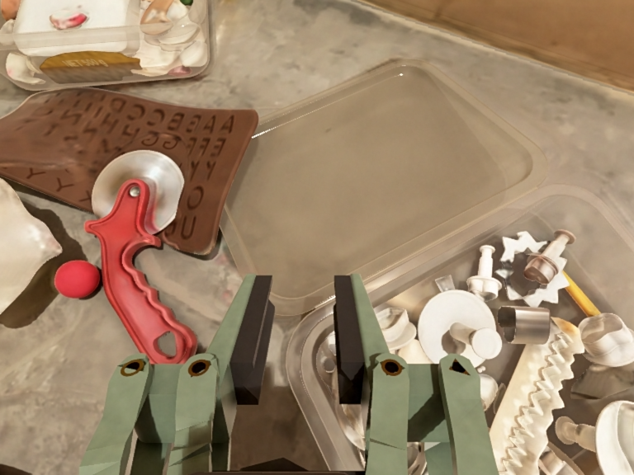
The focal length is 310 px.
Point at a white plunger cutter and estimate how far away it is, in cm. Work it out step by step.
Pixel: (454, 310)
Edge pixels: (419, 343), (493, 317)
Span in the image = √((493 - 419)² + (343 - 317)²) = 78 px
Physical span ≈ 5.5 cm
Depth = focal length · physical span / span in the image = 310 · 5.5 / 78 = 21.9 cm
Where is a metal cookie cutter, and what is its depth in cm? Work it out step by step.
Pixel: (532, 325)
Edge pixels: (522, 343), (524, 306)
Span in the image = √((524 - 522)² + (343 - 306)²) = 37 px
Physical span ≈ 2.5 cm
Depth = focal length · physical span / span in the image = 310 · 2.5 / 37 = 20.9 cm
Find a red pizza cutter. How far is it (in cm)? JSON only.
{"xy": [149, 204], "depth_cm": 23.4}
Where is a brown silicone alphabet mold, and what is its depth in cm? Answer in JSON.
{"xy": [55, 150], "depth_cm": 23.8}
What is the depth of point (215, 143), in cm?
23.8
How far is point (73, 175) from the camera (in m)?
0.236
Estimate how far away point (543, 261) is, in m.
0.212
